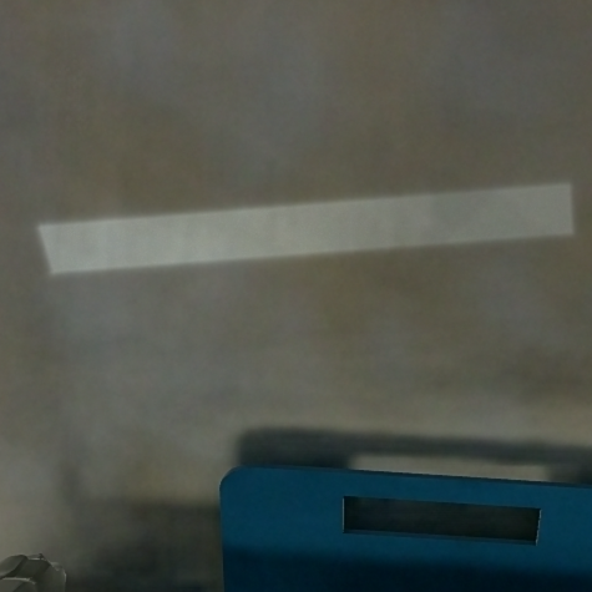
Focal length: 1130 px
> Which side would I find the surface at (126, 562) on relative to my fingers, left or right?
left
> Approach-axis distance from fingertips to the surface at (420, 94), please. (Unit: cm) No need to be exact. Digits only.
2
